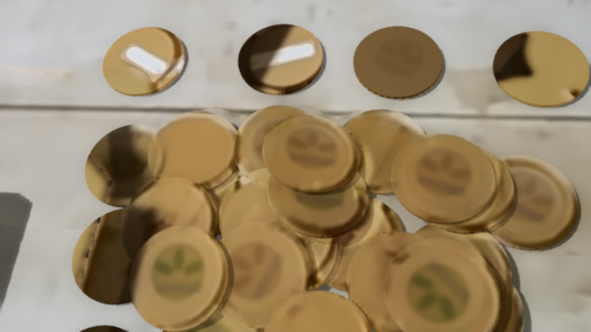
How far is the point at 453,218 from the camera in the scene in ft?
0.973

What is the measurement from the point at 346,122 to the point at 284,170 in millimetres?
54

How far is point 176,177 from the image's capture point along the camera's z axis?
327mm

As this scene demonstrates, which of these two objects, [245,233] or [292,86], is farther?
[292,86]

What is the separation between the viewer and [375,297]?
0.925ft

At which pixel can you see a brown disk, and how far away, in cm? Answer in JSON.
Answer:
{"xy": [420, 60], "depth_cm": 35.4}

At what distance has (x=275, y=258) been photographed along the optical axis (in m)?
0.296

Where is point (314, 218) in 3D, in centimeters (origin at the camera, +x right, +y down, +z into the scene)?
(1.0, 2.8, 29.8)

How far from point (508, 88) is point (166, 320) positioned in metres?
0.234

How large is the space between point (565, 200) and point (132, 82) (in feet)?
0.877

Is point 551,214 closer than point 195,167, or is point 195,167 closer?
point 551,214

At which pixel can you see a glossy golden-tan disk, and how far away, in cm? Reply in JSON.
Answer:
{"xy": [133, 54], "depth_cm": 37.9}

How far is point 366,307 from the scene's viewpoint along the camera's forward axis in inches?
11.02

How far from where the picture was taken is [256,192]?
1.036ft

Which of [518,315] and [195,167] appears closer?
[518,315]

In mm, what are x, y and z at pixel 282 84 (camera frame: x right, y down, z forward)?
(-8, -51, 356)

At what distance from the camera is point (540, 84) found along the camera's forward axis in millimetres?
337

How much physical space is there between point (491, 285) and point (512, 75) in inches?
5.32

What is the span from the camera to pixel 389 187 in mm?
317
